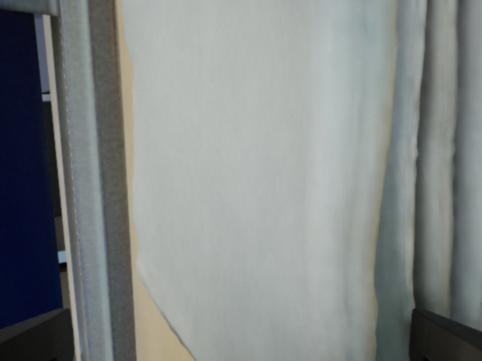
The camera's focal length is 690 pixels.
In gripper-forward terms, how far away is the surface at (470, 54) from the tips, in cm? 1.2
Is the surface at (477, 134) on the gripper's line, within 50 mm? no
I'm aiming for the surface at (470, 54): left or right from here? right
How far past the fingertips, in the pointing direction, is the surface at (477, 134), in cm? 0.7
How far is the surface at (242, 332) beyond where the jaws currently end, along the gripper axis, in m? 0.008
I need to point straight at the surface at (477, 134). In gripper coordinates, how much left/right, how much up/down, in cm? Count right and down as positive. 5.9, -5.2
